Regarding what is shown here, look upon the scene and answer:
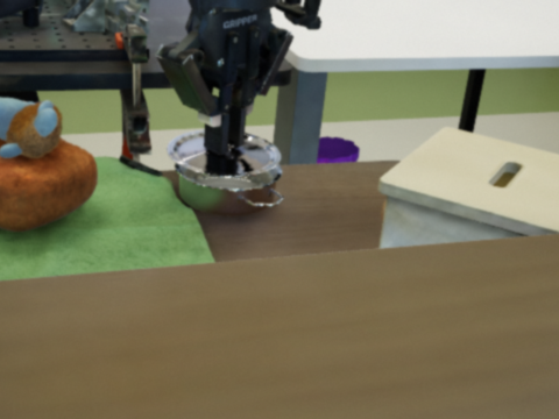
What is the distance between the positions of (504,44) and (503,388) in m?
1.08

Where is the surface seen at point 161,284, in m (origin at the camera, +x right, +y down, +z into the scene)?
(-0.056, 0.035, 0.385)

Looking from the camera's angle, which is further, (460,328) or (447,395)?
(460,328)

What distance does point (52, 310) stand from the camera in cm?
36.0

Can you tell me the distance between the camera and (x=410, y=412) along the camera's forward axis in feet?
1.05

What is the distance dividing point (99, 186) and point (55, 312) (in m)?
0.41

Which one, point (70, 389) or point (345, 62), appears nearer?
point (70, 389)

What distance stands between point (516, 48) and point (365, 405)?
1108 millimetres

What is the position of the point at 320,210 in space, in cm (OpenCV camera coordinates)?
(3.9, 0.1, 76.7)

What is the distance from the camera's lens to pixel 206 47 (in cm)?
63.0

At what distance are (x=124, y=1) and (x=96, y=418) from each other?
68.5 cm

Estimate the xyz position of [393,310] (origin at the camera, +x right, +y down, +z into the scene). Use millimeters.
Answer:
(54, 48, 384)

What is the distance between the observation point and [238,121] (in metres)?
0.69

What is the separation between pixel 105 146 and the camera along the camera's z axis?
8.588ft

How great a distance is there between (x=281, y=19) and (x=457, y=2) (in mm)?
442

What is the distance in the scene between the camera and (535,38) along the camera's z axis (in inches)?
54.51

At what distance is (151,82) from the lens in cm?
85.7

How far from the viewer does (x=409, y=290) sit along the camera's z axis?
401mm

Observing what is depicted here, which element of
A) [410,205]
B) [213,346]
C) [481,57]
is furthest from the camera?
[481,57]

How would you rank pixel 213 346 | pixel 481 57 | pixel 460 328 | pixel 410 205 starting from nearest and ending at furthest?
pixel 213 346
pixel 460 328
pixel 410 205
pixel 481 57

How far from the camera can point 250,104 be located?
690 mm

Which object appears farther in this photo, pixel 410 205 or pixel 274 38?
pixel 274 38

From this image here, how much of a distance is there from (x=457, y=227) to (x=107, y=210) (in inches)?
12.70
